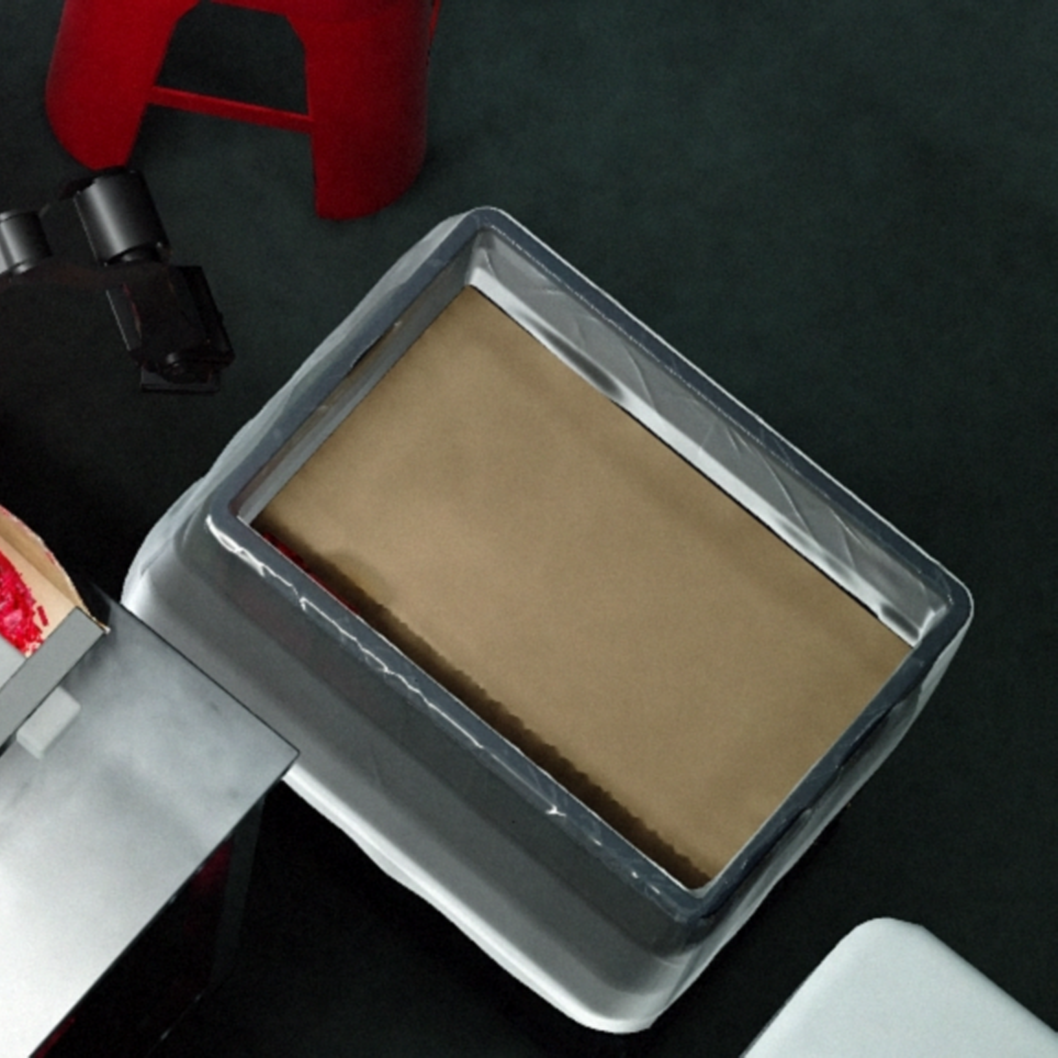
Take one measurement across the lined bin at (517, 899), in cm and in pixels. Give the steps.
Physical size ≈ 57.8 cm
Edge pixels: (281, 389), (809, 844)
Size in the image = √((809 - 281)² + (844 - 389)²) = 697 px
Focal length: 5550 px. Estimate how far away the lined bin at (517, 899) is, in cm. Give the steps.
Depth = focal length × physical size / size in the image = 5550 × 57.8 / 697 = 460.2 cm
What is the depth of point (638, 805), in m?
4.66
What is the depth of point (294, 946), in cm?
526.5
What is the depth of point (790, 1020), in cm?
402.9
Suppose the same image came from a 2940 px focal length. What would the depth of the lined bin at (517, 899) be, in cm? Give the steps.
Depth = focal length × physical size / size in the image = 2940 × 57.8 / 697 = 243.8 cm
